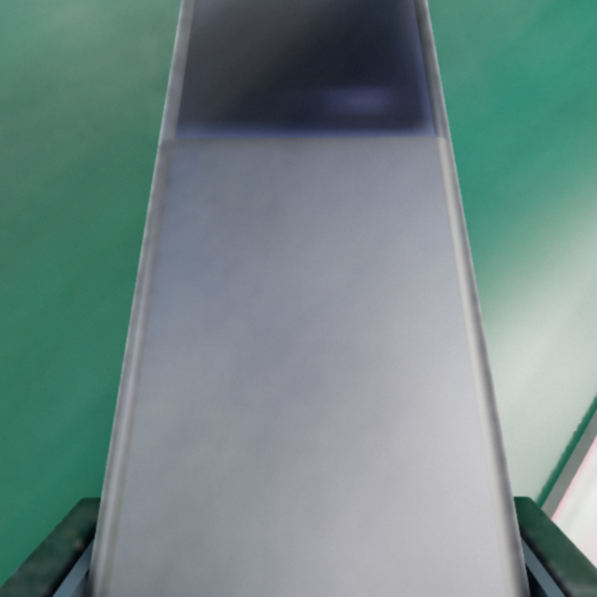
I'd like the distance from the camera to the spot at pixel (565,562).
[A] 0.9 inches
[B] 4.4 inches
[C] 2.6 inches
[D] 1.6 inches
C
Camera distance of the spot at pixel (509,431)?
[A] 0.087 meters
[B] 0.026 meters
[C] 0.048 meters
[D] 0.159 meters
D
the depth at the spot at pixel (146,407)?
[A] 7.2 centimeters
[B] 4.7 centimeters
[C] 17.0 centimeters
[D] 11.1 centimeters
A
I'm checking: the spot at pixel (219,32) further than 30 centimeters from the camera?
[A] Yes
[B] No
B
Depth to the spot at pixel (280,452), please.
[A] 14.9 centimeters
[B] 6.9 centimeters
B
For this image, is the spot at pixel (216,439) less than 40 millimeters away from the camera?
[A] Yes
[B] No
B
